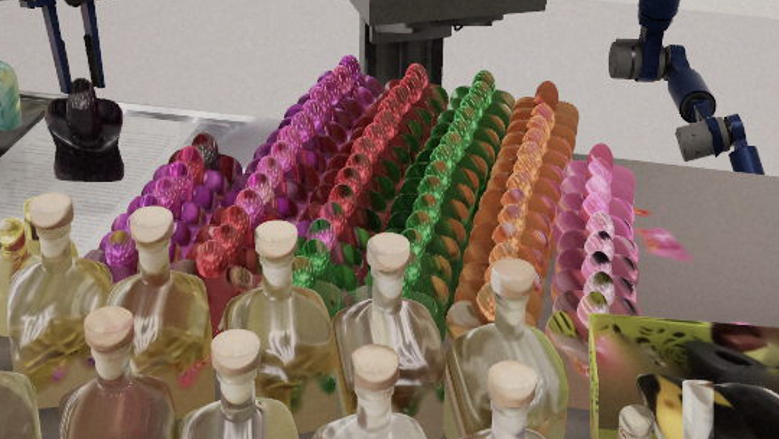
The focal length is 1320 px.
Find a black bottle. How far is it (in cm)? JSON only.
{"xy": [78, 143], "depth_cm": 131.8}
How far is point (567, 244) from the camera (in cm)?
120.4
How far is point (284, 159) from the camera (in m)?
1.282
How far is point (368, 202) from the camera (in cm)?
124.6
